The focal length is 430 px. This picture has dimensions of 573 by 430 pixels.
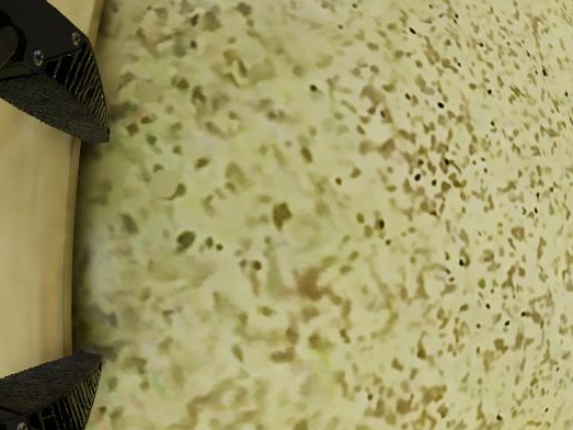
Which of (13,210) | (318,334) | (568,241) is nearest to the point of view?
(13,210)

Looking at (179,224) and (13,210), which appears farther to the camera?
(179,224)

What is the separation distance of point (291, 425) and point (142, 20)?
0.716 feet

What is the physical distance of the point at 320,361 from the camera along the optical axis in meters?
0.20

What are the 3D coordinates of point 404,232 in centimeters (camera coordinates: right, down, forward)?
(6.3, 0.9, 22.2)

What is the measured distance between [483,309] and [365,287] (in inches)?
3.20

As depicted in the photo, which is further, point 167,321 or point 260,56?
point 260,56

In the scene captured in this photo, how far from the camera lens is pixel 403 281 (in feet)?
0.72

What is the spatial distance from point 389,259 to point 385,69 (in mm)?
105

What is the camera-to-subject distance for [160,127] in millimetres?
194

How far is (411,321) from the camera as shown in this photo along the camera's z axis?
0.22m

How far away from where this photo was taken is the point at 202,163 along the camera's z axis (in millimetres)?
198

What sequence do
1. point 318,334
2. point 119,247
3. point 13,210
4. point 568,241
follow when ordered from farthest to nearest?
point 568,241, point 318,334, point 119,247, point 13,210

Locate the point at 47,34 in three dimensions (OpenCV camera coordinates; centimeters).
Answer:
(-7.4, -5.5, 10.9)

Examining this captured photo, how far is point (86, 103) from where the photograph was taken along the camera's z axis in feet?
0.46

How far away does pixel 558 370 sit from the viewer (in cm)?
24.7

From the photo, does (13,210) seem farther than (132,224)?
No

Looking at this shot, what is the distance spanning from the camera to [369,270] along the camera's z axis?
215 mm

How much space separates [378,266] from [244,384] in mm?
89

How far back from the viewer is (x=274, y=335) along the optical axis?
19.9cm

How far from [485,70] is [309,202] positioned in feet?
0.51

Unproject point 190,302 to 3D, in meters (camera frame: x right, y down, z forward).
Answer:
(-0.044, 0.040, 0.190)

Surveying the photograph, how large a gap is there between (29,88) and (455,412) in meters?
0.26
